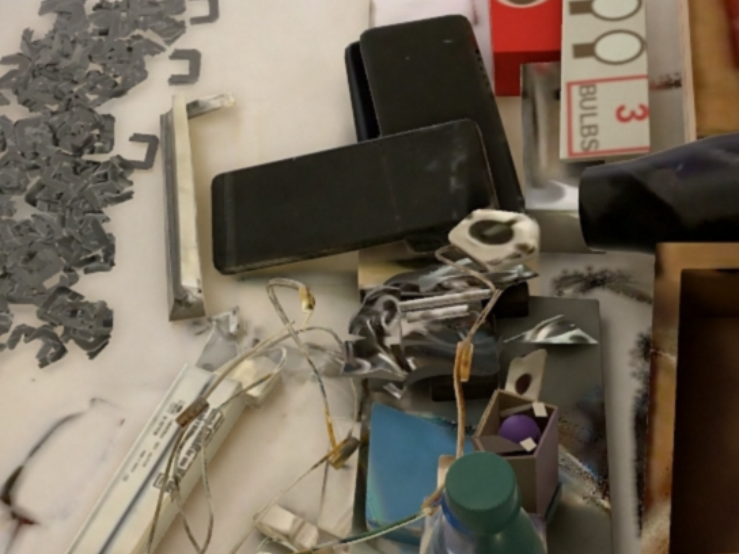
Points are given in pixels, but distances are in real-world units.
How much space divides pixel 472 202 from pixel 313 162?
10.7cm

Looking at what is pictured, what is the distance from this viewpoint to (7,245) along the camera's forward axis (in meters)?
1.655

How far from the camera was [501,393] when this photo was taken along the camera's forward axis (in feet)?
4.808

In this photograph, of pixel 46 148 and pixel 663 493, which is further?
pixel 46 148

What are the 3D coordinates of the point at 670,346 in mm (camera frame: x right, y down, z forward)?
(155, 36, 1478)

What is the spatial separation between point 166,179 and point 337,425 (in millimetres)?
191

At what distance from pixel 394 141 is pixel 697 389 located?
241mm

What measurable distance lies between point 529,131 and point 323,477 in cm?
23.6

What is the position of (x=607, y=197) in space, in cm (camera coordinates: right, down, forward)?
(12.8, -4.3, 154.9)

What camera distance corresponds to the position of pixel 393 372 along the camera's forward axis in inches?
61.11

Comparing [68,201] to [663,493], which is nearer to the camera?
[663,493]

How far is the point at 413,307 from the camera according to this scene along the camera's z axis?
1567 mm

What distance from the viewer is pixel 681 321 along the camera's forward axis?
1.540 m

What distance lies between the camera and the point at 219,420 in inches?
61.44

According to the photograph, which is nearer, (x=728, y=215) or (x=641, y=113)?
(x=728, y=215)

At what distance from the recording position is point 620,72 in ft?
5.381

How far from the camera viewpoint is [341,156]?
164.3 cm
